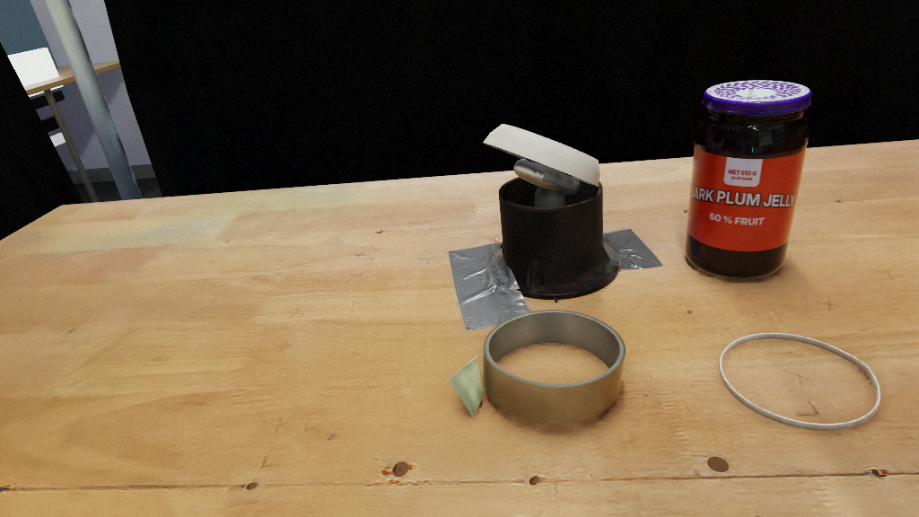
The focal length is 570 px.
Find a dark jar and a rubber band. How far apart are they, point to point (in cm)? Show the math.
Dark jar: at (728, 152), depth ~ 38.0 cm
Rubber band: at (774, 336), depth ~ 35.6 cm
Gap in the image plane ~ 12.1 cm
Depth gap = 38.0 - 35.6 = 2.4 cm
Straight-line distance = sqrt(gap in the image plane**2 + depth gap**2) = sqrt(12.1**2 + 2.4**2) = 12.3 cm
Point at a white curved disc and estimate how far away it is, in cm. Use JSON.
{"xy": [538, 164], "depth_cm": 41.5}
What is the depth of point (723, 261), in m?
0.414
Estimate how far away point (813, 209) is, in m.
0.508
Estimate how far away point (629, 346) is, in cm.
36.5
